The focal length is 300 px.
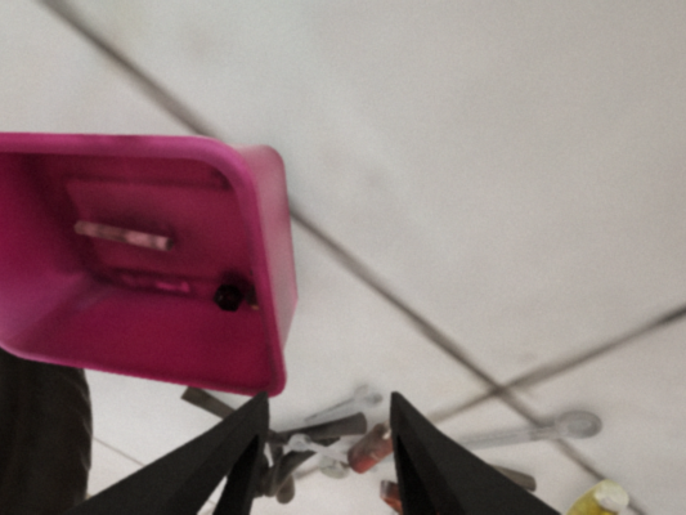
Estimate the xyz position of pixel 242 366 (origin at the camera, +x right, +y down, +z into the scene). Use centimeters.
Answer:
(-5.9, 6.3, 17.1)

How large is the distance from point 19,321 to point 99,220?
0.080 metres

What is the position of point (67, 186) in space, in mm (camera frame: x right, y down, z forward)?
(-174, -45, 186)

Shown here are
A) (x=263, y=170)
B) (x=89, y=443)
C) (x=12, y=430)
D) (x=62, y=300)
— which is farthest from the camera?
(x=62, y=300)

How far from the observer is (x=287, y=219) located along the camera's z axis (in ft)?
0.549

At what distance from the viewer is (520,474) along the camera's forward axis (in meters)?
0.251

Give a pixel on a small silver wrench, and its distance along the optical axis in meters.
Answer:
(359, 393), 0.230 meters

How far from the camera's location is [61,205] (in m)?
0.194

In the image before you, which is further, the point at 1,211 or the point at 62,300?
the point at 62,300

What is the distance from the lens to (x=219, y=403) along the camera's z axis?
0.273 m

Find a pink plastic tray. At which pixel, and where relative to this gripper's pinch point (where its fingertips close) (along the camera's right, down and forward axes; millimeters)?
[113, 281], offset (-167, -40, 106)

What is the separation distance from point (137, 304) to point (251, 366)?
4.27 inches

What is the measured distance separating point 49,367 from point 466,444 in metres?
0.312

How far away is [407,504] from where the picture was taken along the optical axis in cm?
8.9

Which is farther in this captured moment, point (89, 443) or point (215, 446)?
point (89, 443)

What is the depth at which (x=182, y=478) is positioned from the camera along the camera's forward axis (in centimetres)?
6.0

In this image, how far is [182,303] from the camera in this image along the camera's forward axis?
21.3 cm

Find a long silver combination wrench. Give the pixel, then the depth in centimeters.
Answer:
(569, 415), 20.6 centimeters

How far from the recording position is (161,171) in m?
0.169
